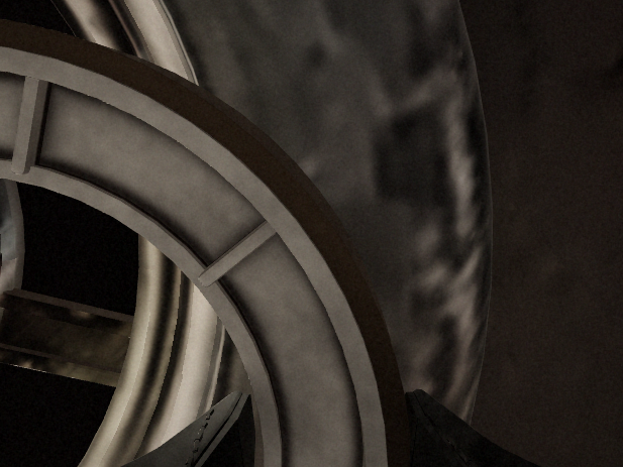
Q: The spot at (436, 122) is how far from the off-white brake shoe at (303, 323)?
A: 80 mm
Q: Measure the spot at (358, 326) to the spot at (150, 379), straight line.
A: 118 mm
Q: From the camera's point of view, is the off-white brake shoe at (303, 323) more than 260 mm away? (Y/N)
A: N
